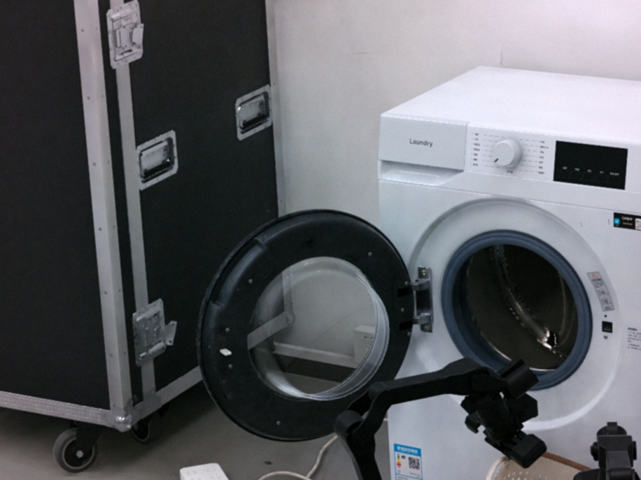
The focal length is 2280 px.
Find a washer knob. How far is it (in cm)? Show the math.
Position in the image: (513, 152)
Edges: (492, 153), (522, 153)
Apparent span = 522 - 492 = 30 px
True span ≈ 5.8 cm
Distance from the camera = focal length × true span / apparent span = 2280 × 5.8 / 30 = 440.8 cm
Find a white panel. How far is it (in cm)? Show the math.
Position in the image: (400, 142)
Edges: (419, 164), (425, 116)
Apparent span = √((425 - 419)² + (164 - 116)²) = 48 px
True span ≈ 9.7 cm
Distance from the camera = focal length × true span / apparent span = 2280 × 9.7 / 48 = 460.8 cm
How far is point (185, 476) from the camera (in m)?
4.990
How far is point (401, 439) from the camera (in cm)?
478.7
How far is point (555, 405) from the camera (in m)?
4.573
